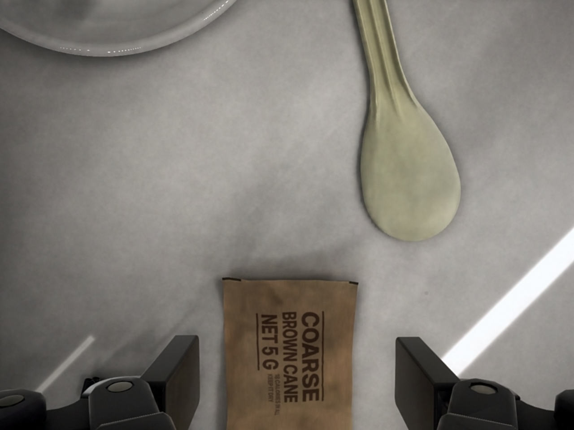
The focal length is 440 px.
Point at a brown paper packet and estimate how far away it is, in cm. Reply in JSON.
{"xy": [310, 372], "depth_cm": 16.1}
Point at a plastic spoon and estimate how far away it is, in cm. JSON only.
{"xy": [407, 199], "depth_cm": 15.6}
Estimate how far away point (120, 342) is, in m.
0.164
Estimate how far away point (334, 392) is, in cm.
16.3
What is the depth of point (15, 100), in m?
0.160
